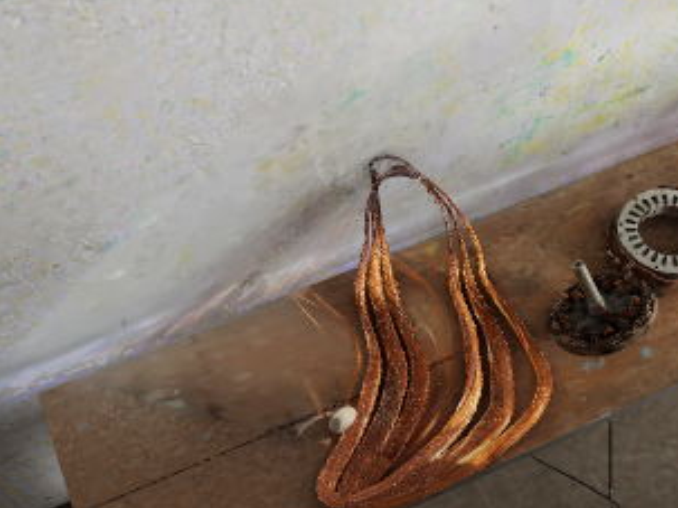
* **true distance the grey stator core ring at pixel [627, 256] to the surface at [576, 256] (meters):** 0.07
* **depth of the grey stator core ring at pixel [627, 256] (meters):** 1.48
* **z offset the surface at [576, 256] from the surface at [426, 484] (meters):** 0.20
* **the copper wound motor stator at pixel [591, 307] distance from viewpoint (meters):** 1.39
